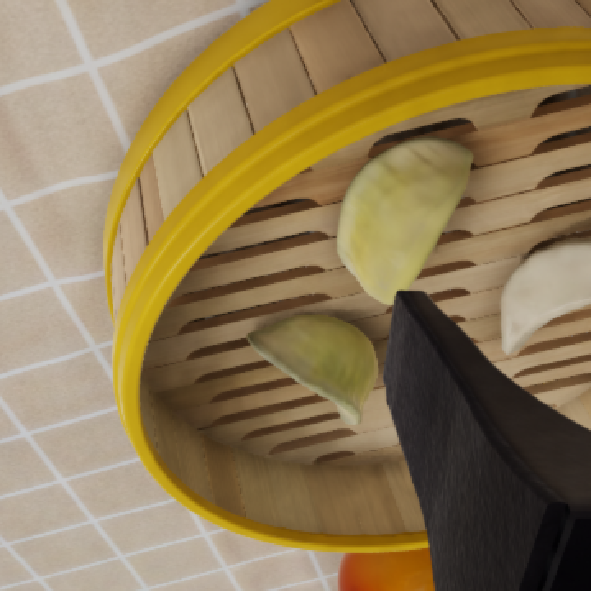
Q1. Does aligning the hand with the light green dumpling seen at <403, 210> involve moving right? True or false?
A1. true

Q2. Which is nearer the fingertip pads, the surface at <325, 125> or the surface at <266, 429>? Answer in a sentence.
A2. Checking the surface at <325, 125> against the surface at <266, 429>, the one nearer my gripper is the surface at <325, 125>.

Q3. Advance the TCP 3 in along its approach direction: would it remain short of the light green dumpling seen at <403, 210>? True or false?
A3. true

